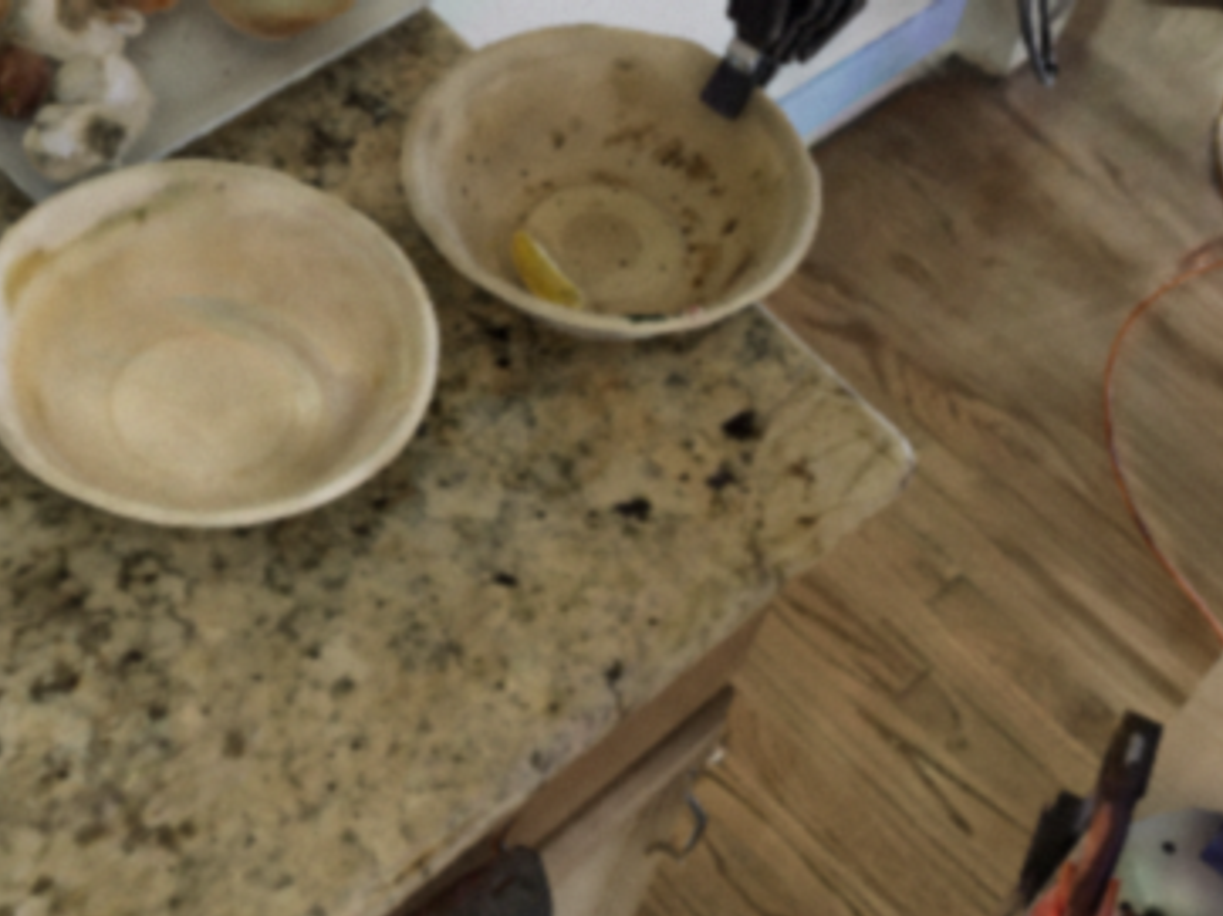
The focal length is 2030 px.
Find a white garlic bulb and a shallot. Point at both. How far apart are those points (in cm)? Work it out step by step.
White garlic bulb: pixel (106, 126), depth: about 98.0 cm
Shallot: pixel (25, 79), depth: about 99.3 cm
Gap across the image: about 5.1 cm
Depth gap = 99.3 - 98.0 = 1.3 cm
Straight-line distance = sqrt(gap across the image^2 + depth gap^2) = sqrt(5.1^2 + 1.3^2) = 5.3 cm
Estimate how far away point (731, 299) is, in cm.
97.2
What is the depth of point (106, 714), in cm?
86.2
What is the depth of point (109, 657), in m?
0.877
